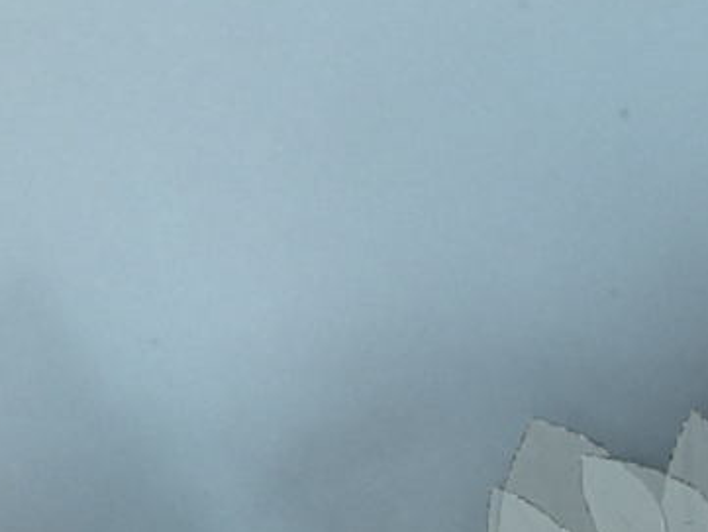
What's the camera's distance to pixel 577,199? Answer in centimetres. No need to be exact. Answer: 20 centimetres.
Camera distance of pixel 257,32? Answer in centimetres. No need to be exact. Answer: 21 centimetres.
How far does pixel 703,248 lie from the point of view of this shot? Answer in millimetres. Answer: 196 millimetres.
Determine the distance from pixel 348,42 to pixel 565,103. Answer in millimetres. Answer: 48 millimetres.
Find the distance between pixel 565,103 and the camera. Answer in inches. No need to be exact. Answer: 8 inches.
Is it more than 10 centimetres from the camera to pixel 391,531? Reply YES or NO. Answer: YES.
